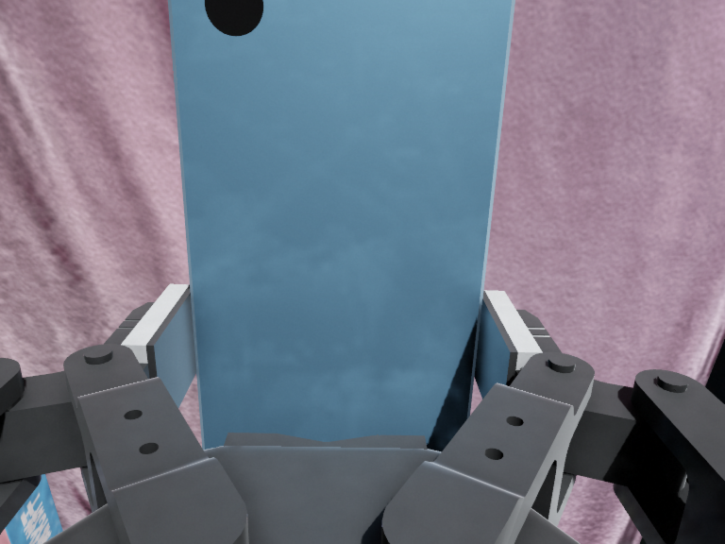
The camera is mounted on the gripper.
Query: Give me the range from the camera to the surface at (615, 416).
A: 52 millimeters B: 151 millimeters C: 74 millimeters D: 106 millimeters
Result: D: 106 millimeters
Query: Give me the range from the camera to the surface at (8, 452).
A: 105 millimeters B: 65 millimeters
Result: A: 105 millimeters
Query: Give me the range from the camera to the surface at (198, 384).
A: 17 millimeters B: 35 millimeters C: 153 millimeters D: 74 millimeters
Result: C: 153 millimeters
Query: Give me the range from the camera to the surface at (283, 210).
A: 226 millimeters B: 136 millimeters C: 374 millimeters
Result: B: 136 millimeters
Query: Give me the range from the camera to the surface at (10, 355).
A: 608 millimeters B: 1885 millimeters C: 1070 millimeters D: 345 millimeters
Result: D: 345 millimeters
